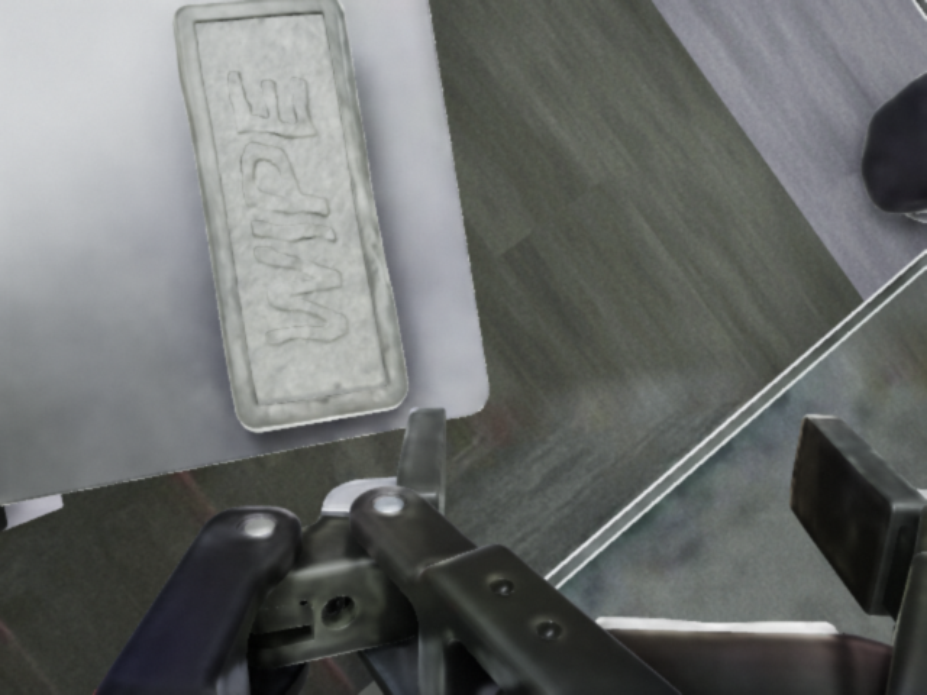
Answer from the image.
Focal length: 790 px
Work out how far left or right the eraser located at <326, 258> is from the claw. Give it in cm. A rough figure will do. Just about 7 cm left.
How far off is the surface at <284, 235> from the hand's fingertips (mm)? Looks like 114 mm.
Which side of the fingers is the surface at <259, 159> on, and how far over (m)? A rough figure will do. It comes to 0.09 m left.
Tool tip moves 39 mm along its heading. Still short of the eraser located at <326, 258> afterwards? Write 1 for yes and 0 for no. 1
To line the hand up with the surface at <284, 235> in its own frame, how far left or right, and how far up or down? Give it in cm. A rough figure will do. Shift 9 cm left and 3 cm up.
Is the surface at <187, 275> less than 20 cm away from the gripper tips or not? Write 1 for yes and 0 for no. 1
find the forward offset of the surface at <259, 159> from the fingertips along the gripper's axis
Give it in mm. Approx. 76 mm.
